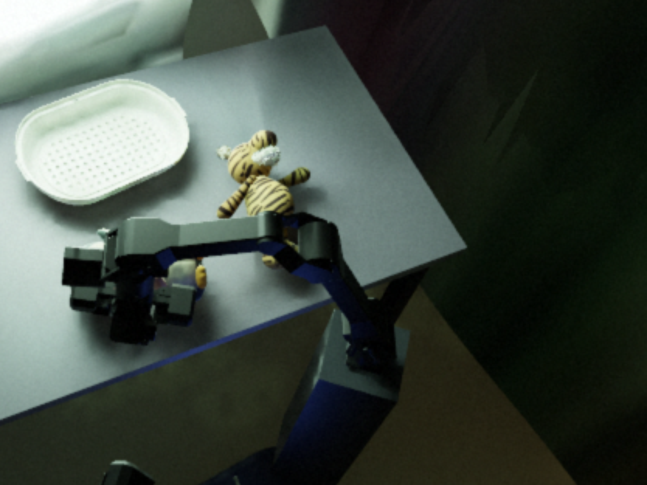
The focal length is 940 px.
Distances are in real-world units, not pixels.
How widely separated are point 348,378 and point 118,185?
54.3cm

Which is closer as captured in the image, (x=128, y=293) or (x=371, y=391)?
(x=128, y=293)

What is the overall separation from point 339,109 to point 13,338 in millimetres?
788

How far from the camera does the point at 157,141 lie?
1.759 meters

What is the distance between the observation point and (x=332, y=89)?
6.306 feet

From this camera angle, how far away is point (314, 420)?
5.681 feet

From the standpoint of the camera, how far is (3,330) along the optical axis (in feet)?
4.946

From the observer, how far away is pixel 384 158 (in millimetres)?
1855

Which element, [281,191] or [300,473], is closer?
[281,191]

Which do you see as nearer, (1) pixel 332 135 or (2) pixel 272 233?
(2) pixel 272 233

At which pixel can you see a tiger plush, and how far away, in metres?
(253, 160), 1.685 metres

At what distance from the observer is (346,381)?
1590 mm

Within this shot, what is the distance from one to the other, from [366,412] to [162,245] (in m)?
0.574

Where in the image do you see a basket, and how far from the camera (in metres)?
[61, 161], 1.691 metres

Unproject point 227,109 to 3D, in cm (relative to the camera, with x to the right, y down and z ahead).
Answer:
(-18.9, -26.3, 183.8)

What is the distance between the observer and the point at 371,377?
1.604 meters

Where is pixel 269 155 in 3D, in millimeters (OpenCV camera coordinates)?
(-97, -156, 1679)

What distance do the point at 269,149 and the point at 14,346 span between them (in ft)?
1.810

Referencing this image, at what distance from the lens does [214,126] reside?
1.810 m
